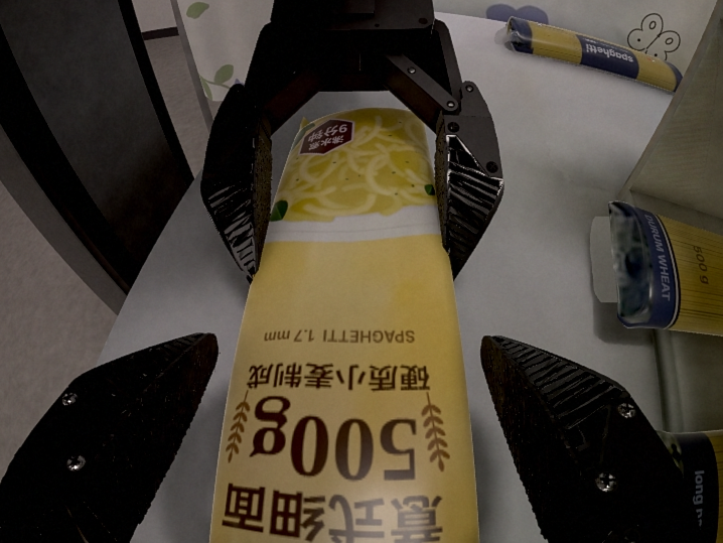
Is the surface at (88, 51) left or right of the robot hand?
Left.
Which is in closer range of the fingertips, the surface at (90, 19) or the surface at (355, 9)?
The surface at (355, 9).
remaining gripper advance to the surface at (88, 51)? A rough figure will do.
Approx. 4 inches.
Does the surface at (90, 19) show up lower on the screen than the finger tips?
No.
